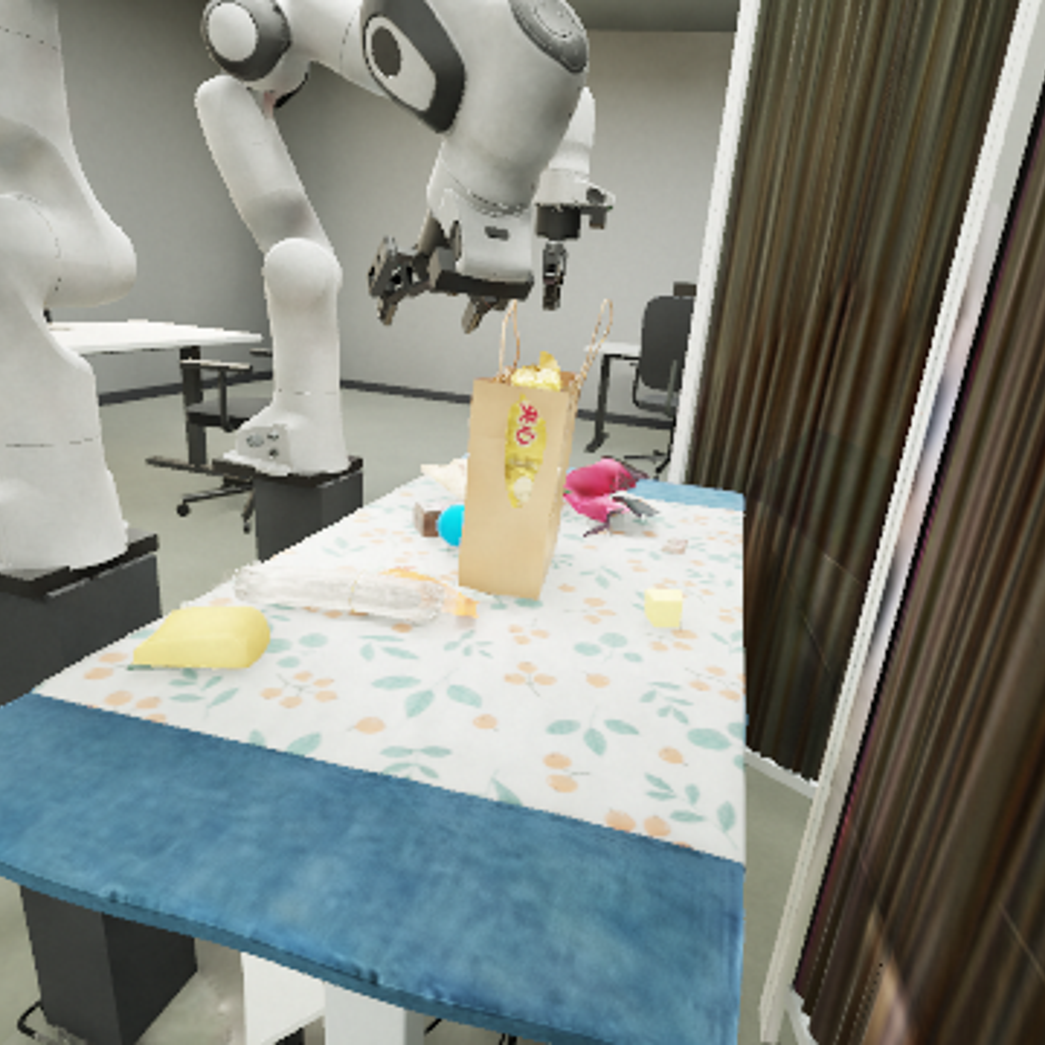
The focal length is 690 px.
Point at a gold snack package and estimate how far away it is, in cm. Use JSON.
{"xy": [523, 416], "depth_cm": 79.4}
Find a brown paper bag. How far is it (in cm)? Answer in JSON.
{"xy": [512, 567], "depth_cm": 84.1}
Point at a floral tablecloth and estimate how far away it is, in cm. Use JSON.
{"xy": [474, 686], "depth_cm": 65.5}
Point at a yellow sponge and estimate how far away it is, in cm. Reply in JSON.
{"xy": [251, 637], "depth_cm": 65.6}
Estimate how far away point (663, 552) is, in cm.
104.8
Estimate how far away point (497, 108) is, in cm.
51.2
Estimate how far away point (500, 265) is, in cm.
58.8
